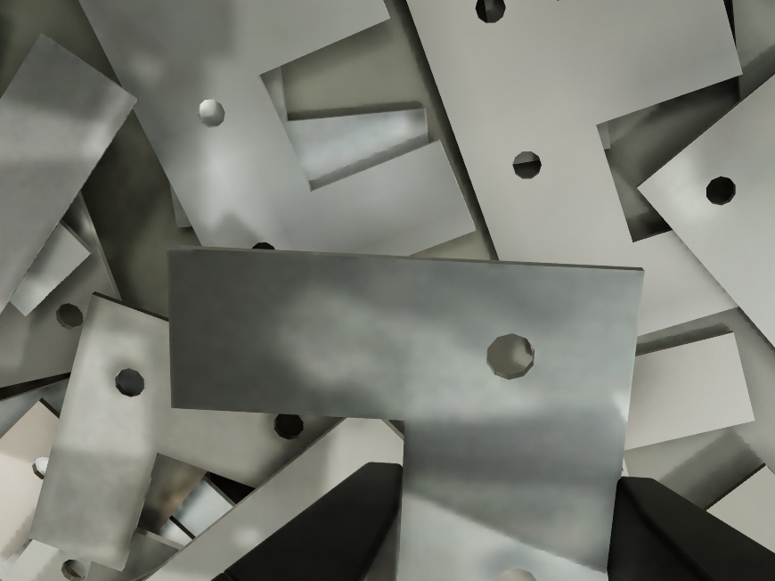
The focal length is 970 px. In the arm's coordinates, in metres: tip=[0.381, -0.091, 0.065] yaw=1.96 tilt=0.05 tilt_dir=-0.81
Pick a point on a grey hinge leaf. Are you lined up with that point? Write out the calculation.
Grey hinge leaf: pixel (18, 167)
Going straight down, the gripper lands at: (491, 296)
Offset right in the image ≈ -0.079 m
Offset up in the image ≈ 0.025 m
Image right, in the arm's axes = (cos(yaw), sin(yaw)) = (cos(1.96), sin(1.96)) = (-0.379, 0.925)
Image up, in the arm's axes = (-sin(yaw), cos(yaw)) = (-0.925, -0.379)
Move = offset right × image right + offset up × image up = -0.079 × (-0.379, 0.925) + 0.025 × (-0.925, -0.379) = (0.007, -0.083) m
Target = tip + move = (0.381, -0.091) + (0.007, -0.083) = (0.388, -0.174) m
Distance to move = √(0.007² + (-0.083)²) = 0.083 m
Lined up (within 0.02 m)? 0.083 ≥ 0.02, so no
